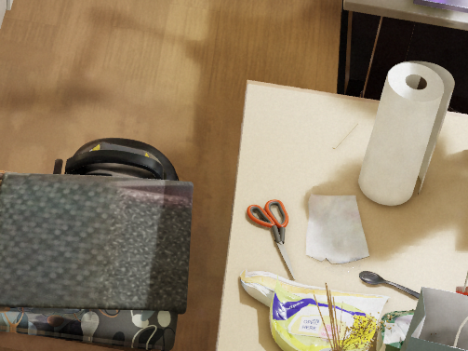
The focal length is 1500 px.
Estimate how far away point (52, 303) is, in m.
3.053
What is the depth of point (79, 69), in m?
4.217
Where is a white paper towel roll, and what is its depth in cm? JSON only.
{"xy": [393, 178], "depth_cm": 293.9}
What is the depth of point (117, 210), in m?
3.252
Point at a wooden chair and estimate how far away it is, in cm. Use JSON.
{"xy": [151, 333], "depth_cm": 306.3}
